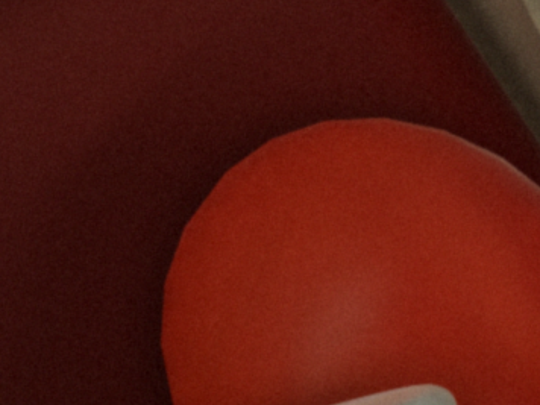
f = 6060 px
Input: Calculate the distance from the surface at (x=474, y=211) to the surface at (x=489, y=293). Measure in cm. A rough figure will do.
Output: 1
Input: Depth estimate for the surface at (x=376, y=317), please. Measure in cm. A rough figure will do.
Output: 55
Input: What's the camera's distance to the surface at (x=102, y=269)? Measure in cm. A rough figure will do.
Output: 59
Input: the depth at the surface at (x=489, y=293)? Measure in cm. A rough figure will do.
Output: 55
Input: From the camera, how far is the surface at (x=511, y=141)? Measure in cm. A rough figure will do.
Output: 60
